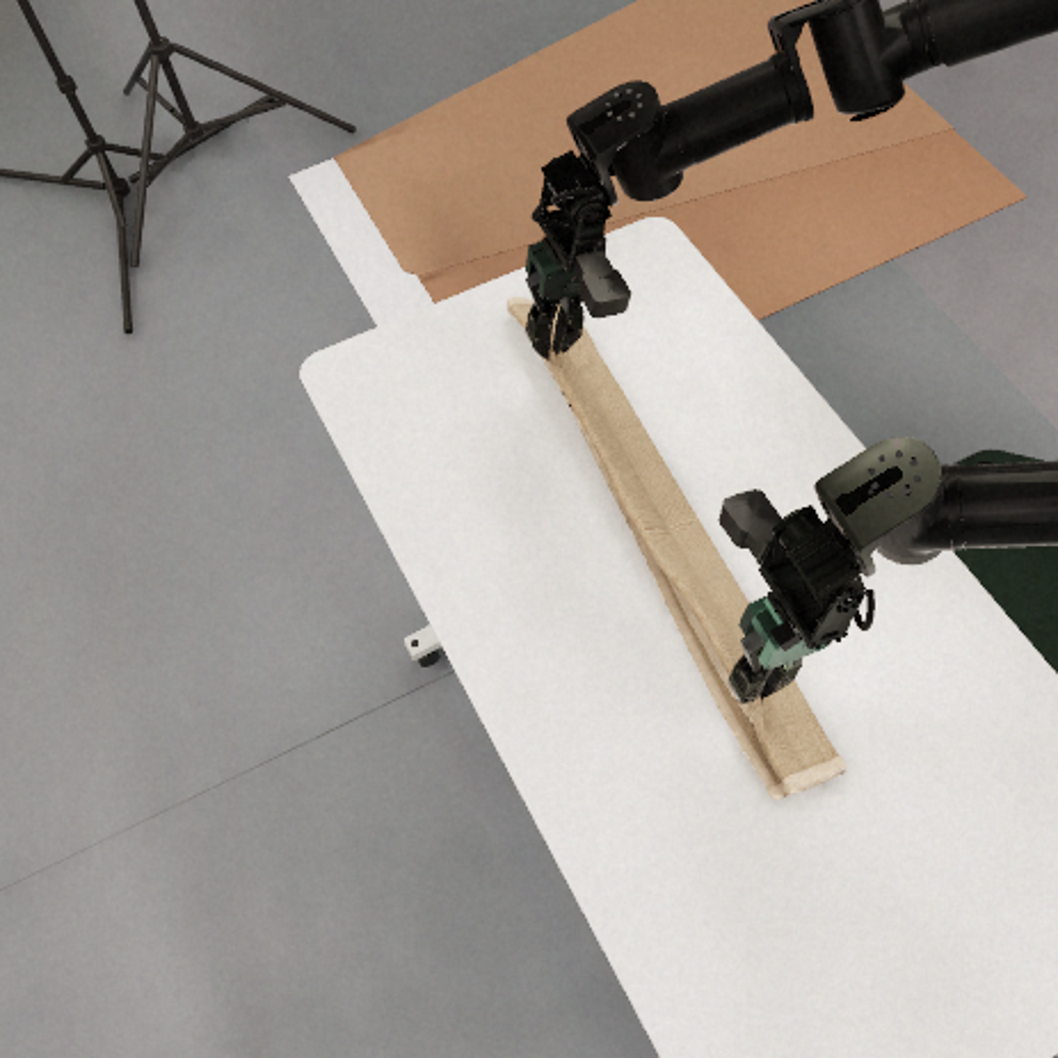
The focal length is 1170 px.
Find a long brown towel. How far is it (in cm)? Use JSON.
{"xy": [782, 732], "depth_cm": 128.0}
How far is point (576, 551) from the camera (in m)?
1.444
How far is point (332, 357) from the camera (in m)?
1.628
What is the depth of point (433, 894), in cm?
200.7
